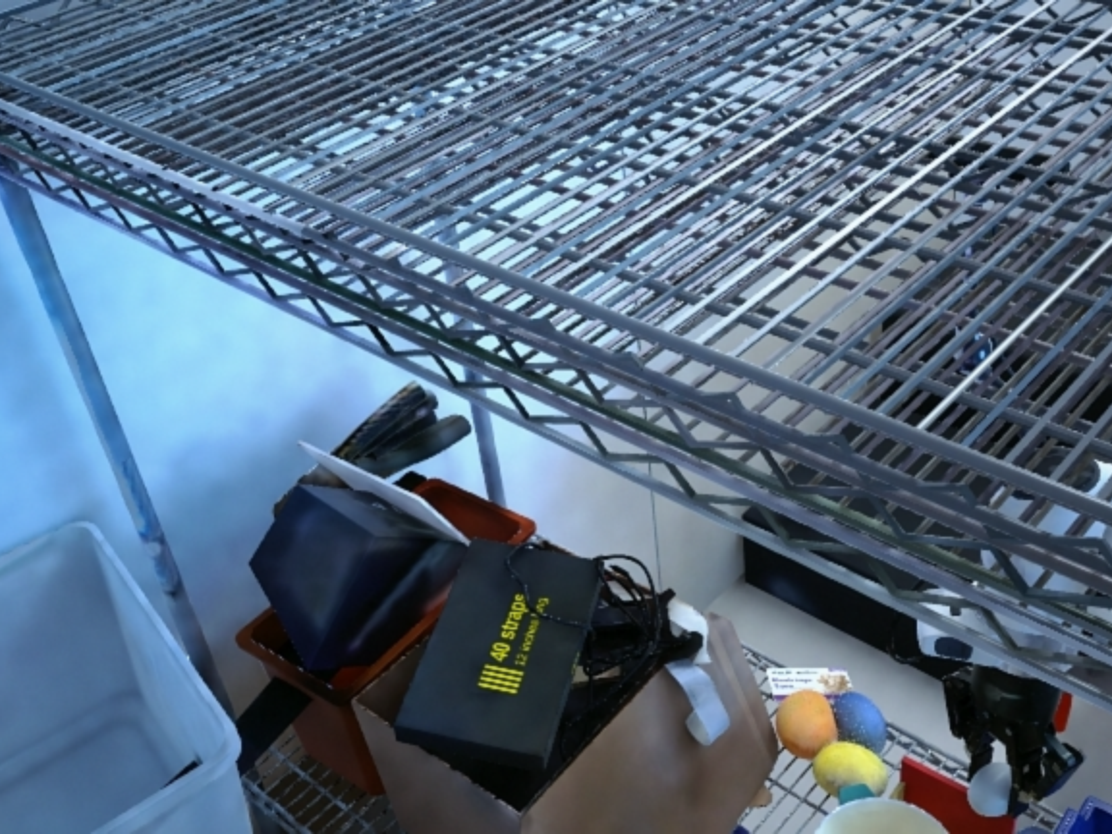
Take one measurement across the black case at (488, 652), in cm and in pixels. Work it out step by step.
Physical size ≈ 16.0 cm
Edge pixels: (430, 635), (572, 678)
Size in the image = √((572 - 430)² + (678 - 635)²) = 148 px
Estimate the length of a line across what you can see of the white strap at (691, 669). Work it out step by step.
Physical size ≈ 17.0 cm
Edge pixels: (674, 596), (709, 745)
Size in the image = √((709 - 674)² + (745 - 596)²) = 153 px
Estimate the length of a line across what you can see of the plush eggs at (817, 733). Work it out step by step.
Physical size ≈ 12.7 cm
Edge pixels: (776, 733), (886, 733)
Size in the image = 886 - 776 = 110 px
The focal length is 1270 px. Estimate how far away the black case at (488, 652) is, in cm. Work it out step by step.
Depth = focal length · physical size / size in the image = 1270 · 16.0 / 148 = 137.3 cm
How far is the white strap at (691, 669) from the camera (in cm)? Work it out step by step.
Depth = focal length · physical size / size in the image = 1270 · 17.0 / 153 = 141.1 cm
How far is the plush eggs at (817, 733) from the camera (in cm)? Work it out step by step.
Depth = focal length · physical size / size in the image = 1270 · 12.7 / 110 = 146.6 cm
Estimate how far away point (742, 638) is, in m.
2.624
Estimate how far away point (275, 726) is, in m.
1.401
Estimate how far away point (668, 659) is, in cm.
135.0
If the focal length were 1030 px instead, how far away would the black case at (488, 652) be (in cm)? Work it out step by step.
Depth = focal length · physical size / size in the image = 1030 · 16.0 / 148 = 111.4 cm
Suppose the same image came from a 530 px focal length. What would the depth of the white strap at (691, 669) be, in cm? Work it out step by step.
Depth = focal length · physical size / size in the image = 530 · 17.0 / 153 = 58.9 cm
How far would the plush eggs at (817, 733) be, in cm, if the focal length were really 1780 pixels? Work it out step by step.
Depth = focal length · physical size / size in the image = 1780 · 12.7 / 110 = 205.5 cm
